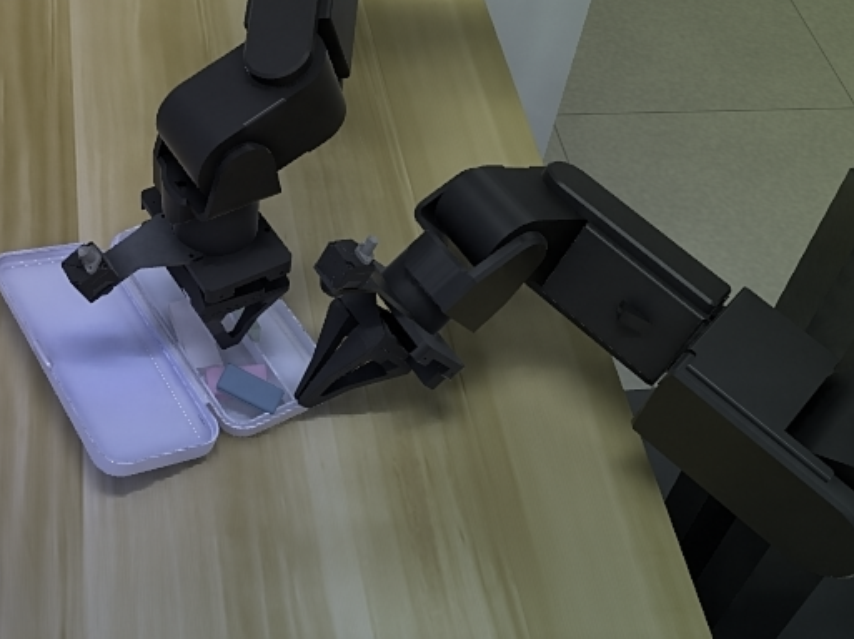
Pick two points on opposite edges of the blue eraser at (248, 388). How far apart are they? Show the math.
True span ≈ 4.4 cm
Endpoints: (221, 375), (278, 404)
Apparent span = √((278 - 221)² + (404 - 375)²) = 64 px
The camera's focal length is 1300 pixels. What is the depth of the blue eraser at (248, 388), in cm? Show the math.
Depth = focal length × true span / apparent span = 1300 × 4.4 / 64 = 89.4 cm
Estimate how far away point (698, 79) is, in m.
2.422
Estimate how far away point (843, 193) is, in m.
0.993
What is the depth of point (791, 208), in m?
2.211
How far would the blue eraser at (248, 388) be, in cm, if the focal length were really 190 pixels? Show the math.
Depth = focal length × true span / apparent span = 190 × 4.4 / 64 = 13.1 cm
